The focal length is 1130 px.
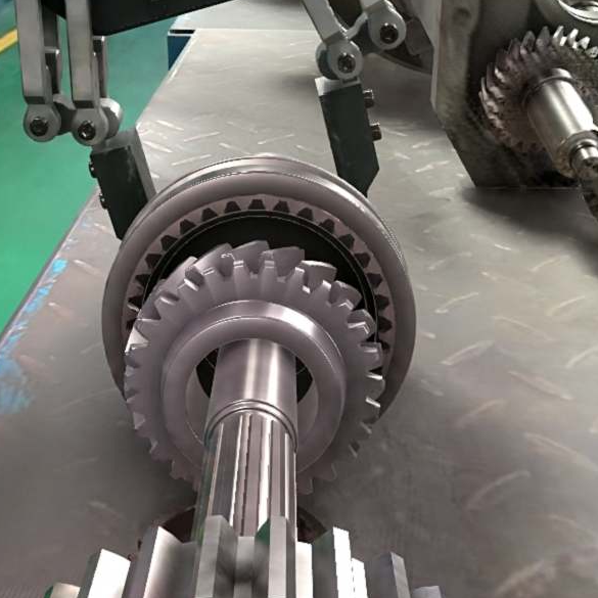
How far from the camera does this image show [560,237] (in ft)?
1.506

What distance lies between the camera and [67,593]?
11.7cm

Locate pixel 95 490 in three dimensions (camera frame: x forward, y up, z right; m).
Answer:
(0.286, -0.049, -0.052)

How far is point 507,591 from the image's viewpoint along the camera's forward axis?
0.252 metres

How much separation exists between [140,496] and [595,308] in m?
0.187

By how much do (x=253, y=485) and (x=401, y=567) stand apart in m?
0.060

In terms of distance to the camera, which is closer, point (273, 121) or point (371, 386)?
point (371, 386)

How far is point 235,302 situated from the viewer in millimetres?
247

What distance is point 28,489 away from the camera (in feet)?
0.940

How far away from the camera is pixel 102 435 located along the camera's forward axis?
31.1cm

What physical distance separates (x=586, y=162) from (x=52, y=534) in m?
0.242

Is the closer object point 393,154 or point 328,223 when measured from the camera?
point 328,223

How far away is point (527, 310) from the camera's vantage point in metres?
0.393

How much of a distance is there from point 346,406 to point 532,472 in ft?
0.231

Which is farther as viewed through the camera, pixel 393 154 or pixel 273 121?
pixel 273 121

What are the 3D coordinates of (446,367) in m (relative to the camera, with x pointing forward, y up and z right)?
(0.353, -0.021, 0.046)

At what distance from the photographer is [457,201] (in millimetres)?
498
